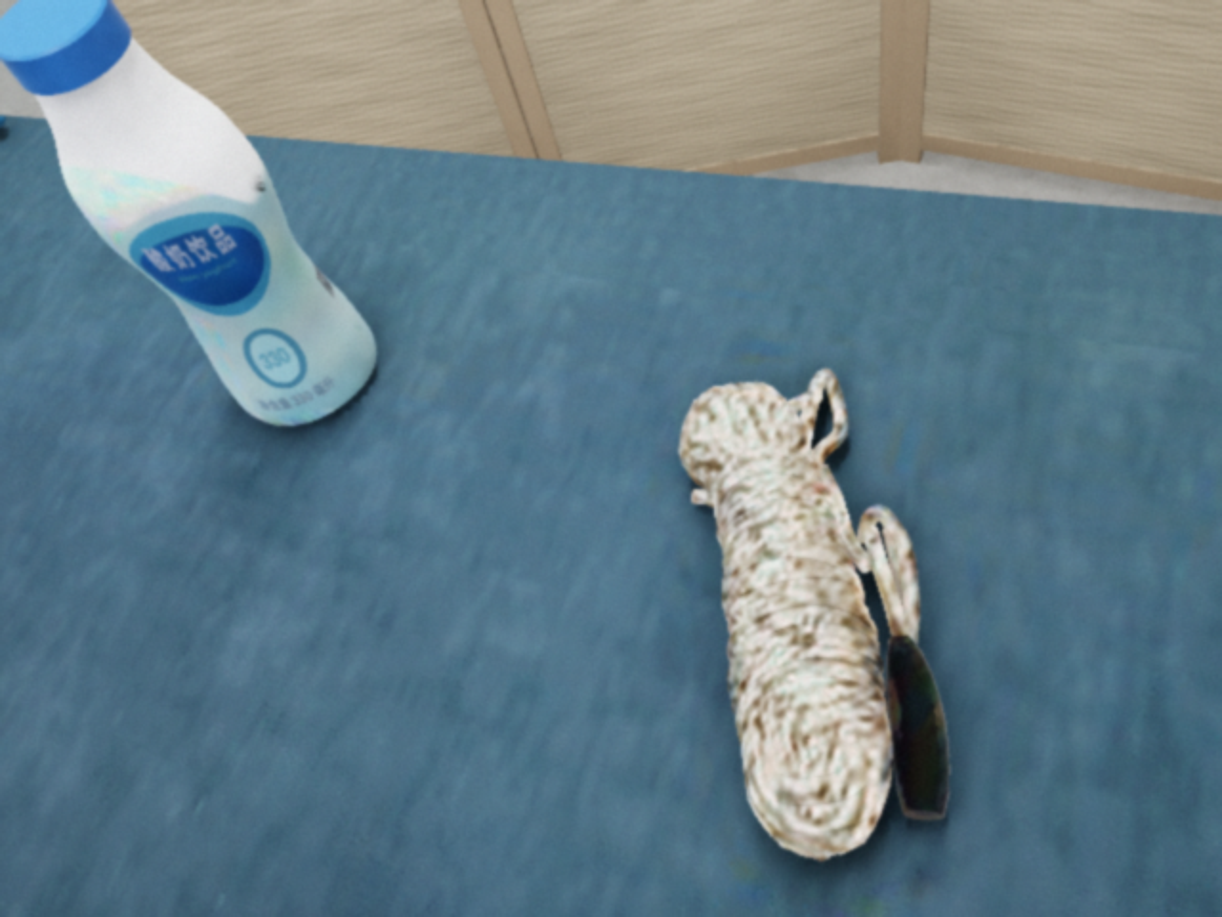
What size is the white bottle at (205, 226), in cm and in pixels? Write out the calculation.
Real size: about 16.1 cm
Edge pixels: (87, 84), (349, 399)
Size in pixels = sqrt((349 - 87)^2 + (399 - 84)^2) = 410 px
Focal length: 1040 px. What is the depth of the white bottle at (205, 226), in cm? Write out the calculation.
Distance from the camera = focal length * real size / size in pixels = 1040 * 16.1 / 410 = 40.8 cm
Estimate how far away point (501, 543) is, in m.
0.409
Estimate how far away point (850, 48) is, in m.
1.316
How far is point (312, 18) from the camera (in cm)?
124.9
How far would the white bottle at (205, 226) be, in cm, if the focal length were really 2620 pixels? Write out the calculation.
Distance from the camera = focal length * real size / size in pixels = 2620 * 16.1 / 410 = 102.9 cm
